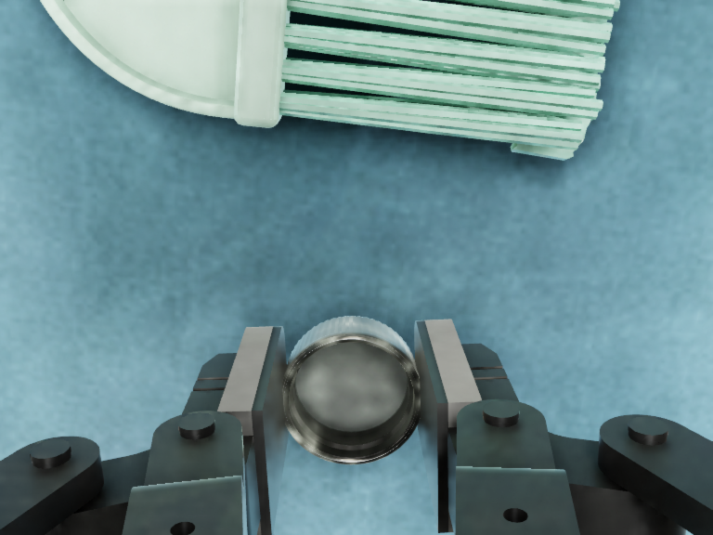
viewer distance to the surface at (550, 26) ... 5.8in
distance camera to the dark grey cap at (325, 391) ... 6.3in
distance the dark grey cap at (325, 391) to the surface at (82, 388) ... 2.3in
viewer distance to the surface at (316, 137) ... 6.5in
less depth (the surface at (67, 190) vs the surface at (577, 501)) ... The surface at (577, 501)
